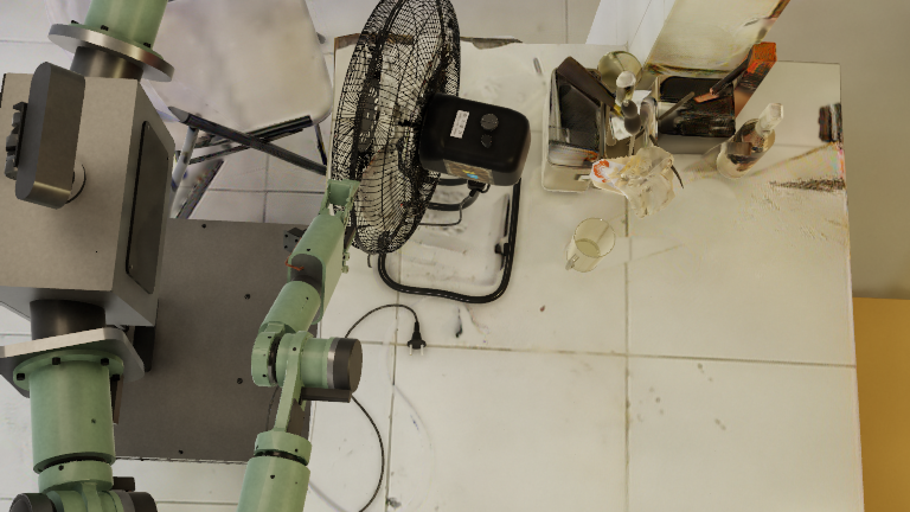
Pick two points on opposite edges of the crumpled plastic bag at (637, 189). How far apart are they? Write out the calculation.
Real size ≈ 9.7 cm
Opposite edges: (629, 157), (645, 216)
Size in the image = √((645 − 629)² + (216 − 157)²) = 61 px
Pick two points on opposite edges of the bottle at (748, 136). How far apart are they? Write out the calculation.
Real size ≈ 5.9 cm
Opposite edges: (739, 128), (765, 152)
Size in the image = √((765 − 739)² + (152 − 128)²) = 35 px
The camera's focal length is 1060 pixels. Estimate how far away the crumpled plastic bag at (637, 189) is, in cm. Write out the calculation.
Depth = focal length × real size ÷ size in the image = 1060 × 9.7 ÷ 61 = 168.6 cm
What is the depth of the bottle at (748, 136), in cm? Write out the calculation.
Depth = focal length × real size ÷ size in the image = 1060 × 5.9 ÷ 35 = 178.7 cm
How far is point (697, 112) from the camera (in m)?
1.79
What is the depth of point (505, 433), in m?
1.78
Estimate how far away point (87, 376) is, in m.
1.28
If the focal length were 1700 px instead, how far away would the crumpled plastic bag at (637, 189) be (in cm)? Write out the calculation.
Depth = focal length × real size ÷ size in the image = 1700 × 9.7 ÷ 61 = 270.3 cm
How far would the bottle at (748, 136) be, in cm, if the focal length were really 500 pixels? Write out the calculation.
Depth = focal length × real size ÷ size in the image = 500 × 5.9 ÷ 35 = 84.3 cm
